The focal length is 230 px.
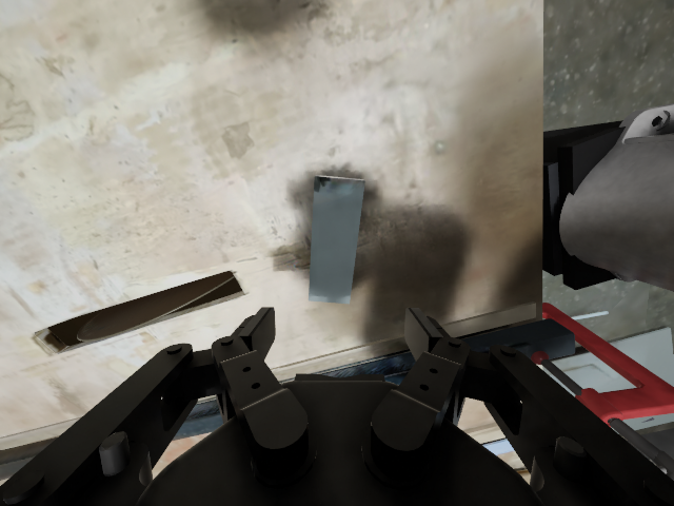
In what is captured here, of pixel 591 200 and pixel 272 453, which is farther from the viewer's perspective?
pixel 591 200

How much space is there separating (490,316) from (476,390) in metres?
0.264

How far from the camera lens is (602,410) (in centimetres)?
22.3

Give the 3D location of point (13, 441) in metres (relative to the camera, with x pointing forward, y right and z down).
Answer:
(0.410, -0.567, 0.329)

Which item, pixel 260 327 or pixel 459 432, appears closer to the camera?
pixel 459 432

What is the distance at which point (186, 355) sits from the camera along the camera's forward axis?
0.091 meters

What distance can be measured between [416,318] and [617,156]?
0.270 m

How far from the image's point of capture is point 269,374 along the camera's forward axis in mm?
72

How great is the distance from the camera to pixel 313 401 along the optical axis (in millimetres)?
70

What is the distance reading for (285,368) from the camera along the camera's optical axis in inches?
13.56

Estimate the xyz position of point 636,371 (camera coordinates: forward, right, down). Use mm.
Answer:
(250, 321, 127)

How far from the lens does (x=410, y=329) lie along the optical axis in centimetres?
13.4

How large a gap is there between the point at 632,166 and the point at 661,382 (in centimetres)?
22.0

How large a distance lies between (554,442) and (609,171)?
0.284m

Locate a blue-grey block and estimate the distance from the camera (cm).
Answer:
[347, 200], 24.0 cm

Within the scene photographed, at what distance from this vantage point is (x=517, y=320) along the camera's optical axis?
31.2 centimetres

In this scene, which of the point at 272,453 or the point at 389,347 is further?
the point at 389,347

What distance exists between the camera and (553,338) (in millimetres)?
286
